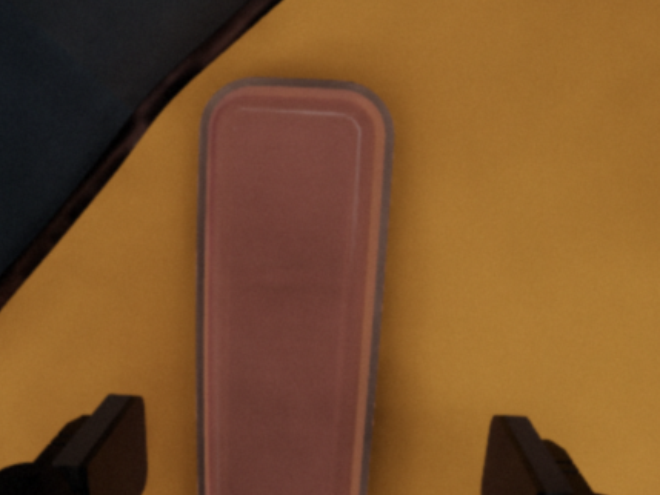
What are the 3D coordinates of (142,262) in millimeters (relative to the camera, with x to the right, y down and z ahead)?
(-54, 3, 204)

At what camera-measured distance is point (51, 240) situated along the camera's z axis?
7.98 inches

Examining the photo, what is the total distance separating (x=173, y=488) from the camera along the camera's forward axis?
8.47 inches

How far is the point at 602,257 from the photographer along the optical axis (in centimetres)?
20.3

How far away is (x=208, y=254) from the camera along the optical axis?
0.181 metres

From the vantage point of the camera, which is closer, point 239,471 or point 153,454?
point 239,471

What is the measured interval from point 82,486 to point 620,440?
6.75 inches

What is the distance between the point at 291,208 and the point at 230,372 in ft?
0.148

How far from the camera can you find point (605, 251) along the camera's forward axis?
0.203 metres

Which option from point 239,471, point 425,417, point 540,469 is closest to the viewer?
point 540,469

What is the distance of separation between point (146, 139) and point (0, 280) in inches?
2.48

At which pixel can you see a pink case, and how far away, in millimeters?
(299,260), 178 millimeters

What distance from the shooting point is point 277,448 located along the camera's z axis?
0.608 feet

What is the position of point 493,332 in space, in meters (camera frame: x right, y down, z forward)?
(0.048, 0.024, 0.207)

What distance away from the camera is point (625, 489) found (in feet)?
0.705

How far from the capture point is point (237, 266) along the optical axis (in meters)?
0.178
